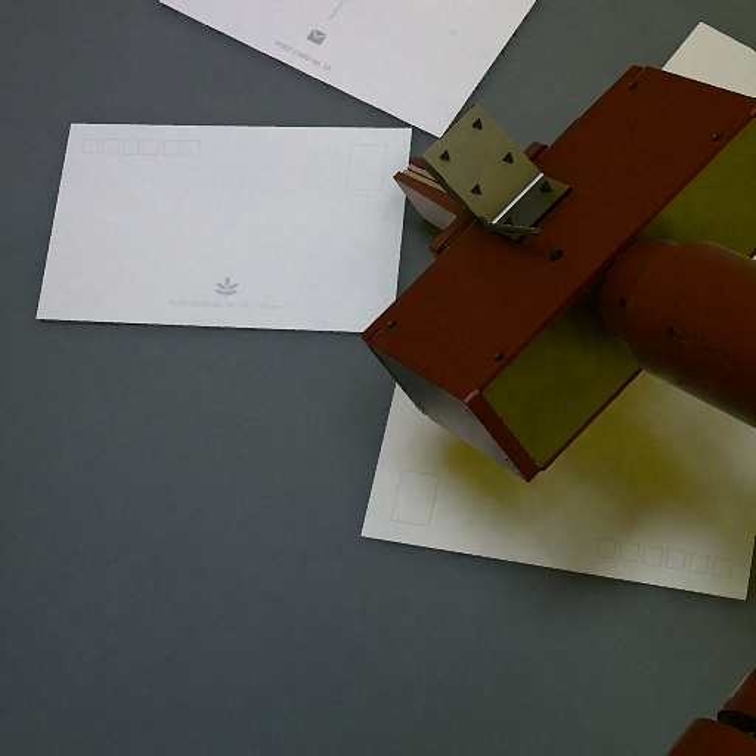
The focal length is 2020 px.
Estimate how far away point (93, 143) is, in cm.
83.5
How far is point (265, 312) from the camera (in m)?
0.794
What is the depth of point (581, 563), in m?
0.738
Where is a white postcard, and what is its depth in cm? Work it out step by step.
Pixel: (338, 239)
Opposite edges: (54, 218), (401, 231)
Size in pixels = sqrt((401 - 54)**2 + (231 - 218)**2) = 347 px
Physical size ~ 14.2 cm
Distance = focal length * physical size / size in pixels = 2020 * 14.2 / 347 = 82.7 cm
